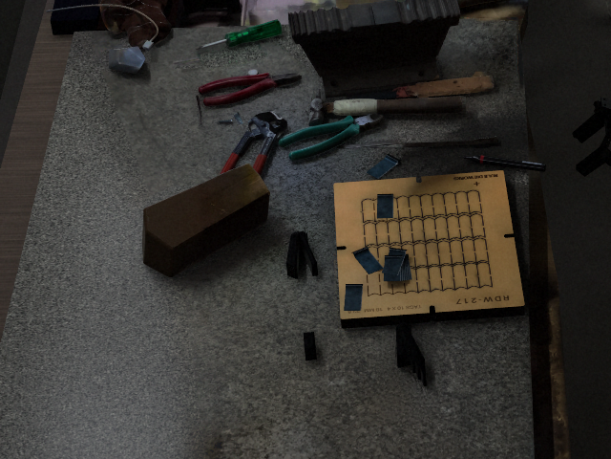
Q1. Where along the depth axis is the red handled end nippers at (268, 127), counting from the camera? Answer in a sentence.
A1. Along the camera's viewing axis, the red handled end nippers at (268, 127) are 3.07 m out.

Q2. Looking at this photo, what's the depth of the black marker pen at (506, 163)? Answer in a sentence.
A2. The black marker pen at (506, 163) appears at a camera distance of 2.97 m.

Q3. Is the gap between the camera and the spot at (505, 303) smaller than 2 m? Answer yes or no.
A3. No

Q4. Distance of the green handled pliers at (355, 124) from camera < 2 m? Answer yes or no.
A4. No

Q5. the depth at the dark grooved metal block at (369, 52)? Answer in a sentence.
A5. The estimated depth of the dark grooved metal block at (369, 52) from the camera is 3.13 m.

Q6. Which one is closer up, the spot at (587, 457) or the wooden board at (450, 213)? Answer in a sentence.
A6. For the spot at (587, 457) versus the wooden board at (450, 213), closer to the camera is the wooden board at (450, 213).

